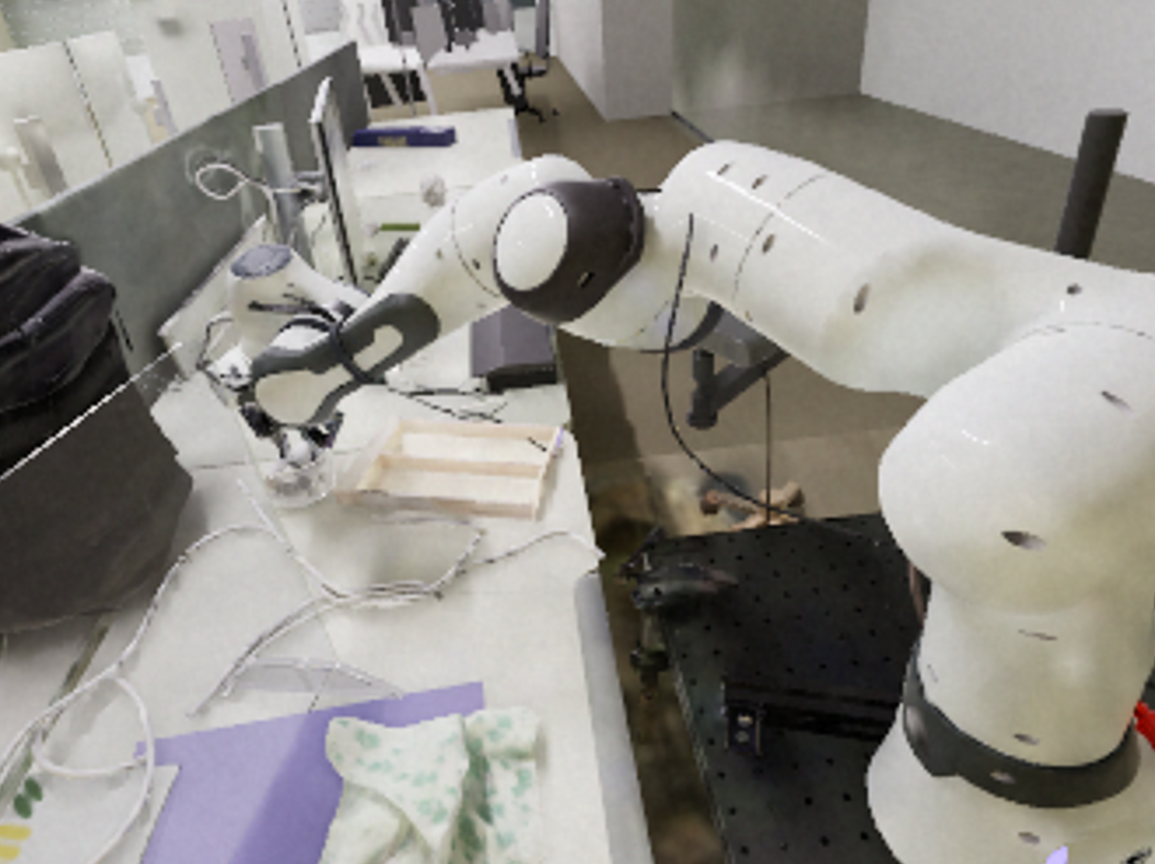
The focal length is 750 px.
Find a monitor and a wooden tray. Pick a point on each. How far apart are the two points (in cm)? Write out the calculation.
Monitor: pixel (330, 180), depth ~ 132.6 cm
Wooden tray: pixel (414, 473), depth ~ 111.7 cm
Gap in the image plane ~ 52.4 cm
Depth gap = 132.6 - 111.7 = 20.9 cm
Distance = sqrt(gap in the image plane**2 + depth gap**2) = sqrt(52.4**2 + 20.9**2) = 56.4 cm
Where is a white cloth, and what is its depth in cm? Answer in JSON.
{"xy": [439, 827], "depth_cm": 58.8}
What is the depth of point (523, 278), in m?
0.523
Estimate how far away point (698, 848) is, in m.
1.303
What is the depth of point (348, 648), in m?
0.837
